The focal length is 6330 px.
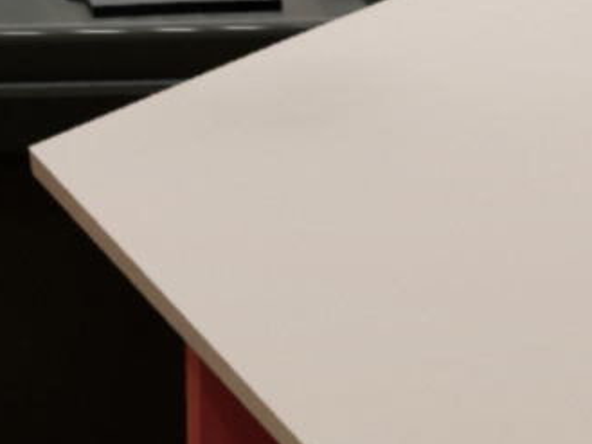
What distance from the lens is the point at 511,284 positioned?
2.447m

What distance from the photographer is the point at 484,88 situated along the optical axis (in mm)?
2704

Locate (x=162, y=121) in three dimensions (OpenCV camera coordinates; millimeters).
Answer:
(-57, -43, 2731)

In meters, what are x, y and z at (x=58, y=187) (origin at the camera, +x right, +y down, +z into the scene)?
(-0.100, -0.014, 2.675)

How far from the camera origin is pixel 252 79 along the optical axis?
277.1 centimetres

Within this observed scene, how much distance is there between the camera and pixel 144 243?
8.426 ft

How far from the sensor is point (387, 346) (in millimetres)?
2399

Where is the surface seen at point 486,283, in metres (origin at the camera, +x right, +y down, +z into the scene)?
(0.074, 0.024, 2.454)

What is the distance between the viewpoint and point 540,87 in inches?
106.08

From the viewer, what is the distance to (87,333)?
294.6 centimetres

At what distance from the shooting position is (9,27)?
2916 millimetres

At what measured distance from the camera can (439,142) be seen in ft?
8.660
